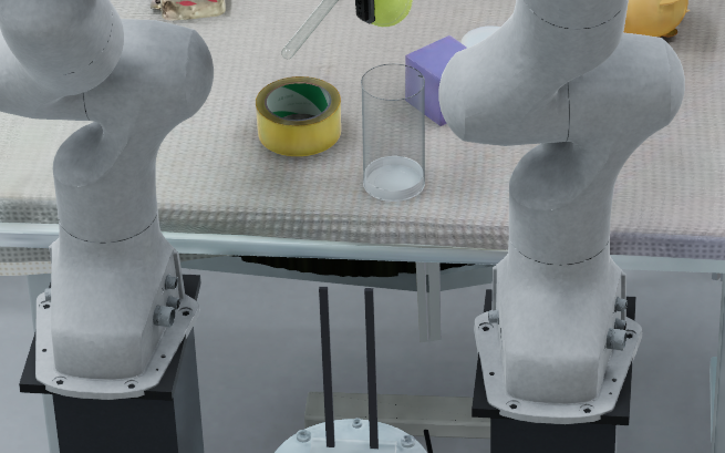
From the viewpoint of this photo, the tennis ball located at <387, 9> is 3.28 m away.
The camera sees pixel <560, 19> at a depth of 2.75 m.
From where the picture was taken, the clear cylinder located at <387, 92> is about 3.36 m away.
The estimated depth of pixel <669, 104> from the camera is 2.92 m.
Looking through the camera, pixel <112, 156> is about 3.01 m away.
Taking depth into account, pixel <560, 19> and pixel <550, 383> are 0.47 m apart.
